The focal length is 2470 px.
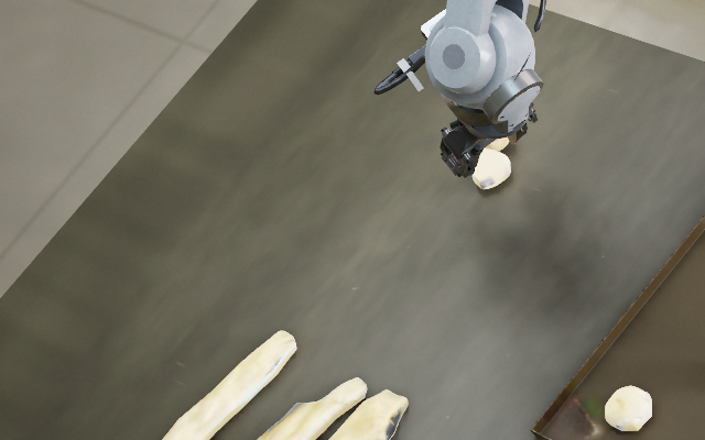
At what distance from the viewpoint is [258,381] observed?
8.168 ft

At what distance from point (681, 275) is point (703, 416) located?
0.17m

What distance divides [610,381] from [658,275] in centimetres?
12.1

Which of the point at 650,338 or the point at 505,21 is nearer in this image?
the point at 505,21

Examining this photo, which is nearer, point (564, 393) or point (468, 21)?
point (468, 21)

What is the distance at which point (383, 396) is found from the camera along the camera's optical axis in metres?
2.42

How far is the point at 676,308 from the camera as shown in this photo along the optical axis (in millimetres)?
2371

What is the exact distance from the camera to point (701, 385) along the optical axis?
2305 millimetres

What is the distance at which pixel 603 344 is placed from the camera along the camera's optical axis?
2.37 metres

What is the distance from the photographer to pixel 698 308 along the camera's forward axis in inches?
92.99

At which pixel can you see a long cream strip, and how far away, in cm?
[237,391], 248.4 cm

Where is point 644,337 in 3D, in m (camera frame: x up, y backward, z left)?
(-0.112, -2.364, -0.280)

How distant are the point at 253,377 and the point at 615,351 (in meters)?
0.37

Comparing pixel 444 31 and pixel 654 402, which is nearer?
pixel 444 31

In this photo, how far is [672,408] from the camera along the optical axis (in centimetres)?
230.1

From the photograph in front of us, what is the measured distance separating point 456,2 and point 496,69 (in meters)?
0.07

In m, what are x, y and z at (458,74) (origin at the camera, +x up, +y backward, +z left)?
(0.128, -2.165, -0.093)

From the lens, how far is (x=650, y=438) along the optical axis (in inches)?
90.12
